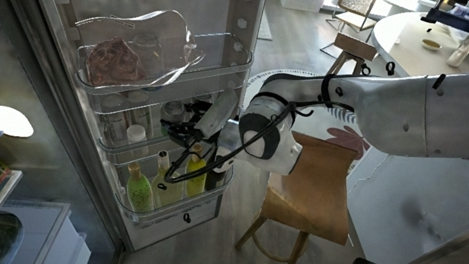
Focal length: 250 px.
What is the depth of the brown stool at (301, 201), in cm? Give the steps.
Physical size ~ 34.1 cm
Endpoints: (266, 190), (347, 215)
Size in the image = sqrt((347 - 266)**2 + (215 - 190)**2) = 85 px
Depth = focal length * physical size / size in the image = 250 * 34.1 / 85 = 100.3 cm
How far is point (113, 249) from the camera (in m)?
1.20
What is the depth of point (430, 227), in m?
1.11
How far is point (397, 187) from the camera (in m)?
1.31
